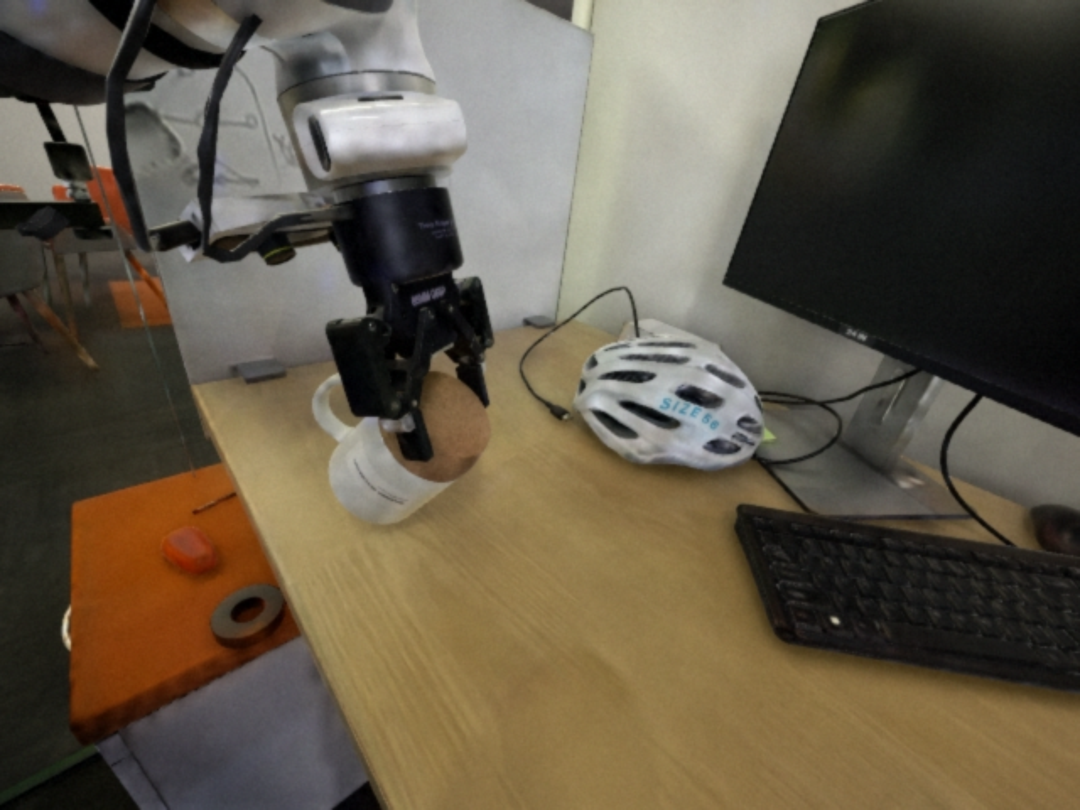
**Question:** Between the white bike helmet seen at 677,400 and the black keyboard seen at 972,621, what's the distance (cm)? Return JSON.
**Answer:** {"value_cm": 29.9}

**Question:** What's the actual width of the white bike helmet seen at 677,400 (cm)? Return JSON.
**Answer:** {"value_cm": 23.0}

**Question:** What depth would a depth sensor at the camera report for the white bike helmet seen at 677,400 (cm)? Return JSON.
**Answer:** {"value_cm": 49.2}

